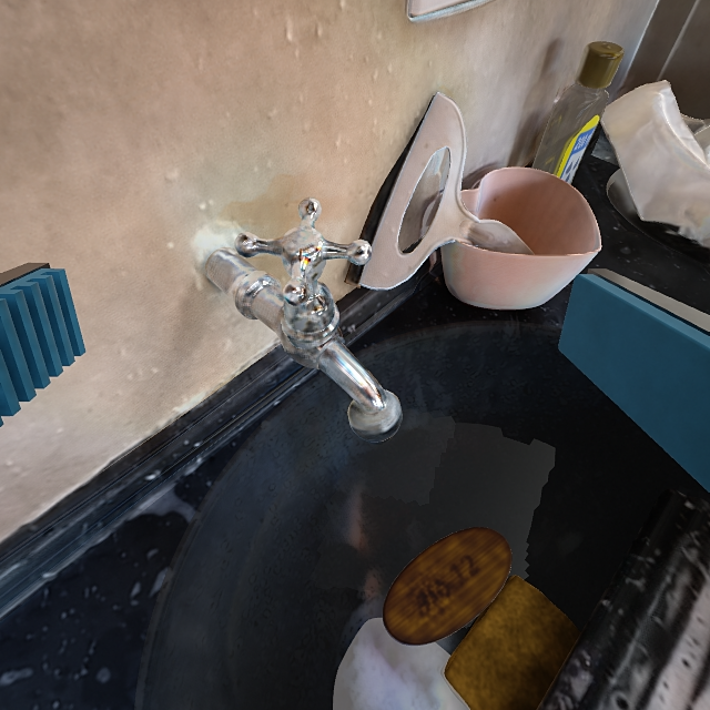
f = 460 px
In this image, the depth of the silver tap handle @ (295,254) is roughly 0.159 meters.
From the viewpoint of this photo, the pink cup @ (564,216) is 0.395 meters away.
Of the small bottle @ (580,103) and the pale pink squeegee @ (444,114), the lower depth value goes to the pale pink squeegee.
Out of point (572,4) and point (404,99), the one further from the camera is point (572,4).
